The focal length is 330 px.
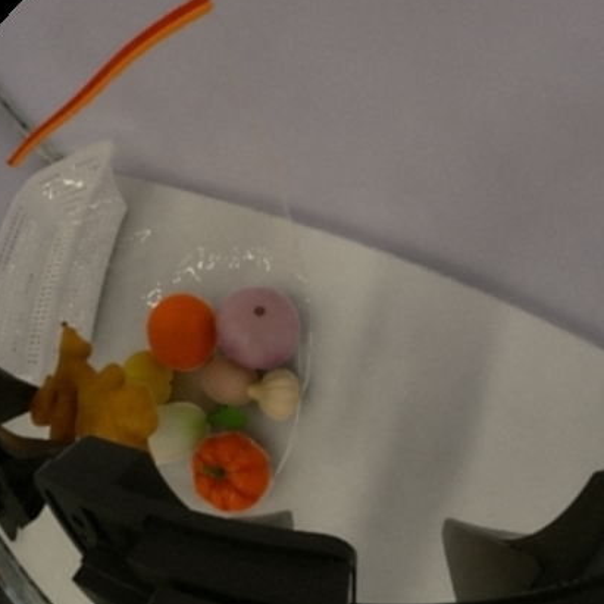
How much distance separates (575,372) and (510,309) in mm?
104

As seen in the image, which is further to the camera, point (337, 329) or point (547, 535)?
point (337, 329)

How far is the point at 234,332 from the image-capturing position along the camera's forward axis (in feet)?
0.925

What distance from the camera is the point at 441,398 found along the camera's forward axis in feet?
0.934

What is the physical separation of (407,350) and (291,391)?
0.396 ft

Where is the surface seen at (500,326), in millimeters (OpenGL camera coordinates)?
(203, -23, -296)

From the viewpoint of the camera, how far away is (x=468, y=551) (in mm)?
84

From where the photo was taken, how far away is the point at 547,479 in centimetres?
22.8

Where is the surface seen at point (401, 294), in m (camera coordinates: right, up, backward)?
(0.103, 0.008, -0.330)

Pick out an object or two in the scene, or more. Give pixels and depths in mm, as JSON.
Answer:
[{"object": "pinkish-purple onion", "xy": [254, 316], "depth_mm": 285}, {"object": "red-orange pumpkin", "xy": [232, 462], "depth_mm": 256}, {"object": "pinkish egg", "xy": [216, 376], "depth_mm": 289}, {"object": "small beige garlic", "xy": [279, 394], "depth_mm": 275}, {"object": "orange round fruit", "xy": [193, 331], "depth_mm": 290}, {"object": "white plastic basket", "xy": [18, 357], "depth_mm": 415}]

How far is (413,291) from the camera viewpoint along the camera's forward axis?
1.078 feet

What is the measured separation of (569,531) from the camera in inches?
1.46

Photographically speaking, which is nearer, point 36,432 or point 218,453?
point 218,453

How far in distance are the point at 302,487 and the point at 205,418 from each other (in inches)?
4.49

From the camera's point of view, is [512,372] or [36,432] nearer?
[512,372]

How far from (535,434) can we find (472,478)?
0.081 metres

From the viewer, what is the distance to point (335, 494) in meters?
0.274

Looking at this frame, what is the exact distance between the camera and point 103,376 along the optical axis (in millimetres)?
203
